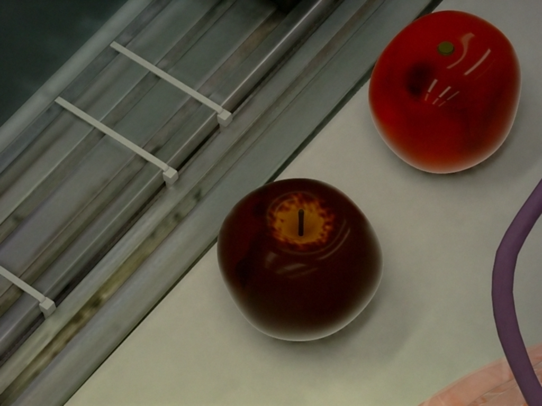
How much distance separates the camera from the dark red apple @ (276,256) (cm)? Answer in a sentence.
I'd say 90.4 cm.
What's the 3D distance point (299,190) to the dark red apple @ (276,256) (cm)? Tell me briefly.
Close to 4.1 cm.
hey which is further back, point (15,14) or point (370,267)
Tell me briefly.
Looks like point (15,14).
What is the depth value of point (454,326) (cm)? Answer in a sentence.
I'd say 97.3 cm.
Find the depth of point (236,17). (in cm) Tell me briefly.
Maybe 109.1 cm.
